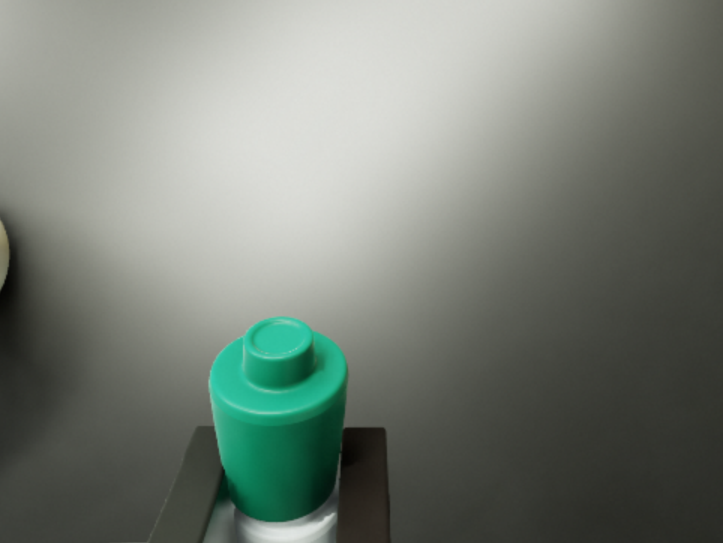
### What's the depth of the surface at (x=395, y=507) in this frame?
28.3 cm

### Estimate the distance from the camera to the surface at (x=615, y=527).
27.1 cm

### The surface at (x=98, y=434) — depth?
30.5 cm

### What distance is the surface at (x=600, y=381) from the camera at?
27.8 cm

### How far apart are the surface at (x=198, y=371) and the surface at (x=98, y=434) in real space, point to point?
4.8 cm

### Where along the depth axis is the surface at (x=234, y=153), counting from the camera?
31.2 cm

